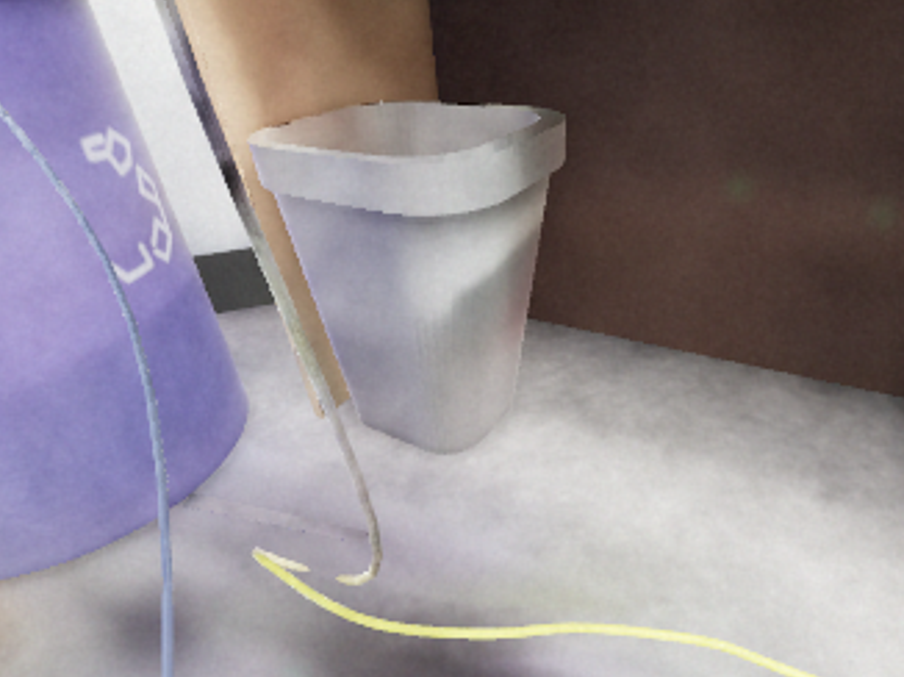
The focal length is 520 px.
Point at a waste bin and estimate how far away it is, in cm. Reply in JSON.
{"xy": [456, 184], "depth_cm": 44.1}
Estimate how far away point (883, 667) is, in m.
0.478
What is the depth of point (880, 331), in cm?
73.3
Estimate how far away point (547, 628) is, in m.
0.511
